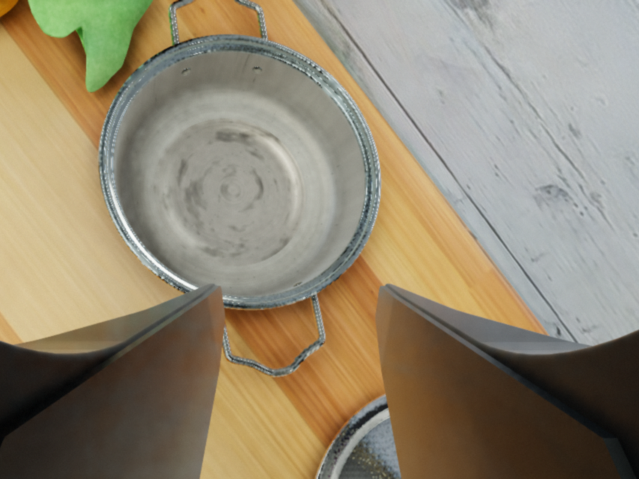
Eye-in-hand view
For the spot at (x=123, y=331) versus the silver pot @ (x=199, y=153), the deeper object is the silver pot @ (x=199, y=153).
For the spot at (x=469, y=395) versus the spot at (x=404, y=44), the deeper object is the spot at (x=404, y=44).
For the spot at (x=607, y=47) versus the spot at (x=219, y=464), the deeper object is the spot at (x=219, y=464).
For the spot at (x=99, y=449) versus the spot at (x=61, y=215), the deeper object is the spot at (x=61, y=215).
